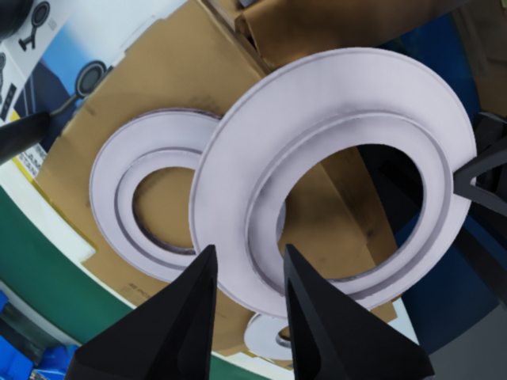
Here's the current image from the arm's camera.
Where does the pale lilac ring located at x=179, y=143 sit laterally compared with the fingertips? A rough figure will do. left by 0.06 m
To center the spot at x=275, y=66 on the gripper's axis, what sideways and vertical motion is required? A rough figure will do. right by 0.02 m, up by 0.07 m
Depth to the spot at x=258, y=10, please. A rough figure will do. 0.12 m
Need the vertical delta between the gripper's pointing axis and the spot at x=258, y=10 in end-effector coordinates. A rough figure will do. up by 0.11 m
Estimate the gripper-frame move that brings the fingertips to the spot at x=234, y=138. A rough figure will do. left by 0.01 m, up by 0.04 m, forward by 0.03 m
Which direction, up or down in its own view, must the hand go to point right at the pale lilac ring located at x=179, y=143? up
